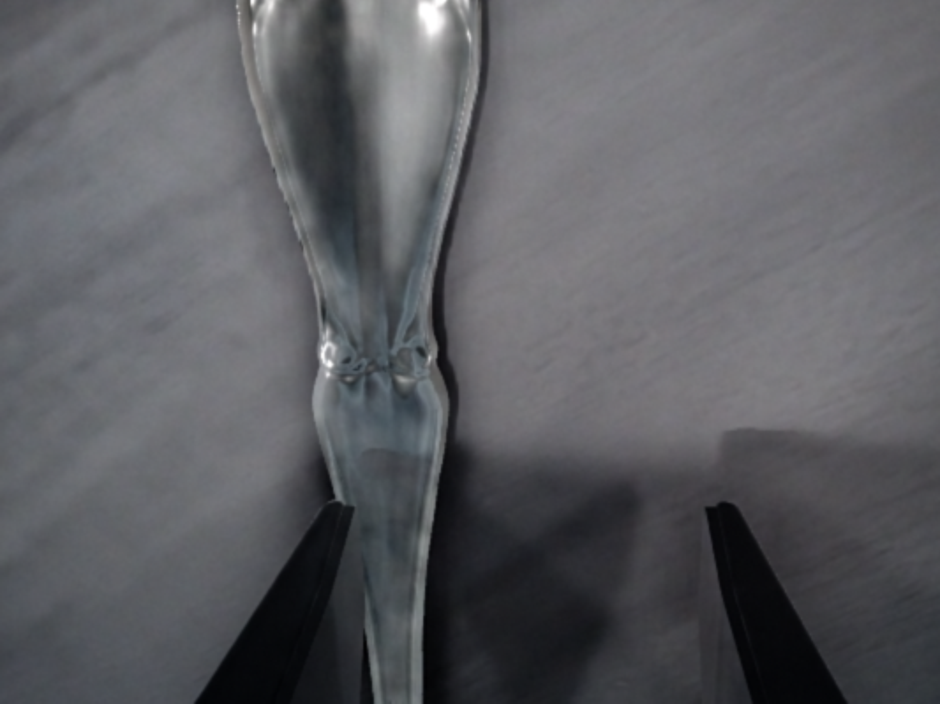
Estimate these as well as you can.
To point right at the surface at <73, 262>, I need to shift 0.041 m to the left and 0.024 m up.
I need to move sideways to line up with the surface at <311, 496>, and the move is 0.023 m to the left.
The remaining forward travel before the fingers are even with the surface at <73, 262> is 0.011 m.
